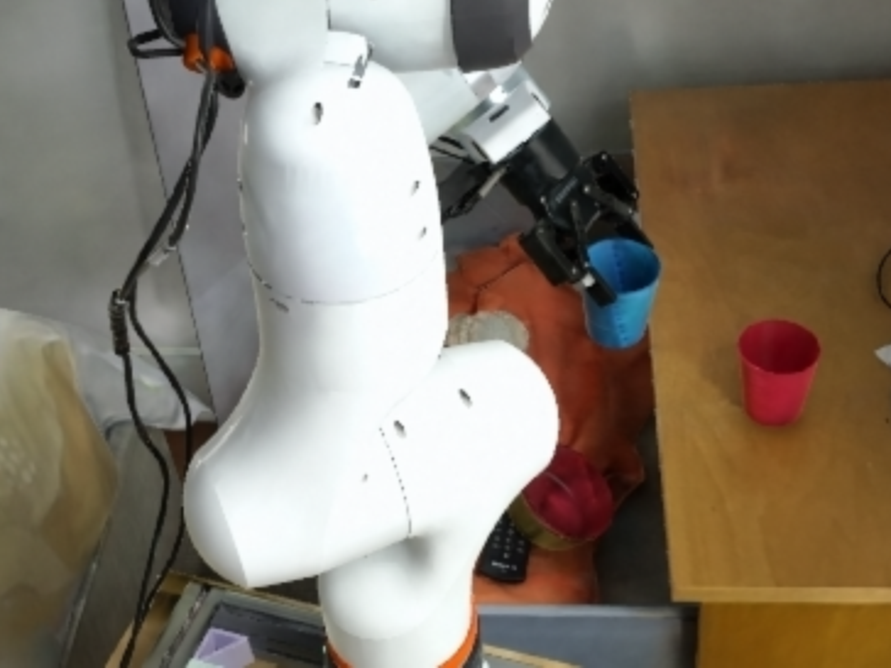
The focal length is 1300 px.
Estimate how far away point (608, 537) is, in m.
1.487
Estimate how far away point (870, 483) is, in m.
1.226
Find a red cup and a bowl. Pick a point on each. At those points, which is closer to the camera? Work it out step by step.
Red cup: pixel (772, 351), depth: about 130.4 cm
Bowl: pixel (522, 519), depth: about 143.5 cm
Comparison: 130.4 < 143.5
Closer to the camera: red cup
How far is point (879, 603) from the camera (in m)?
1.152
